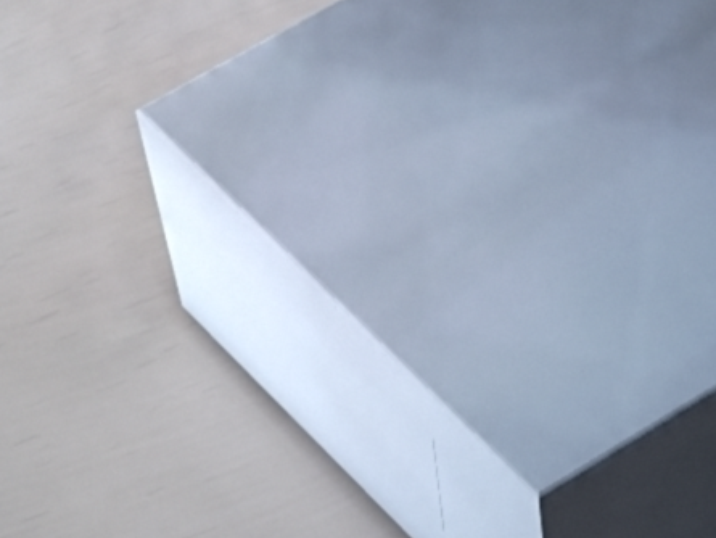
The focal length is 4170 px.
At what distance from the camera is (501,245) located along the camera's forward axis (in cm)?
146.7

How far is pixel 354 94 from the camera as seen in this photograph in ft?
4.957

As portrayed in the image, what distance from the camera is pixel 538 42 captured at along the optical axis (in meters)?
1.517

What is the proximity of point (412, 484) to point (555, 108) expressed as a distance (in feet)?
0.476

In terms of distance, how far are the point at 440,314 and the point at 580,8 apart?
5.59 inches

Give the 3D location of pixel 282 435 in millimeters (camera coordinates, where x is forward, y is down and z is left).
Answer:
(1585, 63, 29)

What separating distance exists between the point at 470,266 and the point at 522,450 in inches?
3.09

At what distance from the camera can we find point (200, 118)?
151.0 centimetres

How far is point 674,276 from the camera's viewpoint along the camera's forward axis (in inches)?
57.24

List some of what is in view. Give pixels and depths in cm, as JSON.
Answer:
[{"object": "white box", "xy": [599, 123], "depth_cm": 149.4}]

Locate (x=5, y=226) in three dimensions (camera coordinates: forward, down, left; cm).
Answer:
(165.2, -1.7, 13.9)

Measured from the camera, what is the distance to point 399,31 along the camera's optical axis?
152.5 centimetres

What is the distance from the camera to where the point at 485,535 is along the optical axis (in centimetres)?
147.8

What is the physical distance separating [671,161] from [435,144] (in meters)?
0.085

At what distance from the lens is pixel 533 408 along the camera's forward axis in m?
1.428
